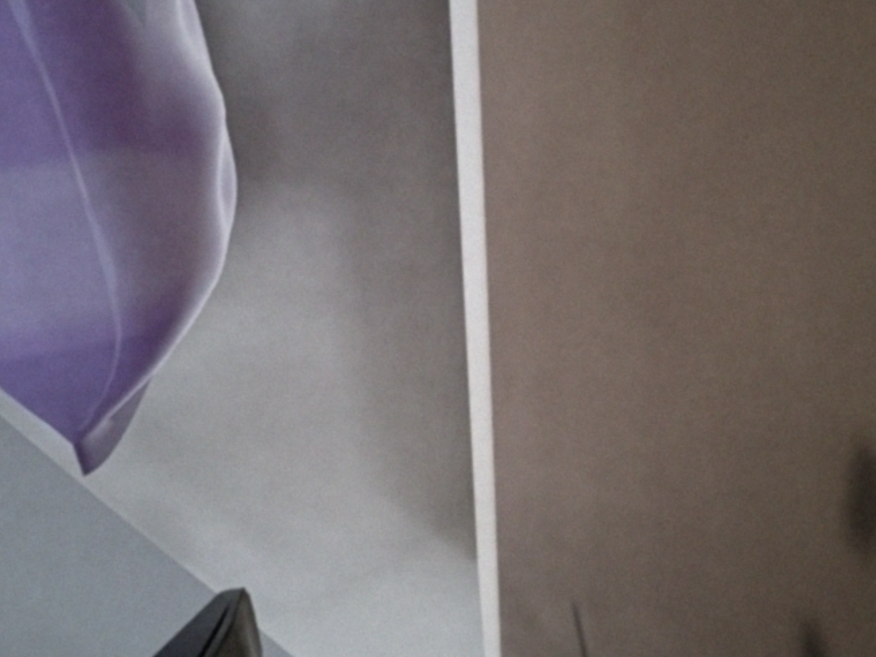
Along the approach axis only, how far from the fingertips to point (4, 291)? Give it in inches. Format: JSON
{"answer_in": 1.3}
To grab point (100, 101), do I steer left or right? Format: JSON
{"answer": "left"}
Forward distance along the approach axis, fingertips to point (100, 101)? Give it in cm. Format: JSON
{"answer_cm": 3.9}
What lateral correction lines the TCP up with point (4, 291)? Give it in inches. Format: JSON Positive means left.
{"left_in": 2.3}
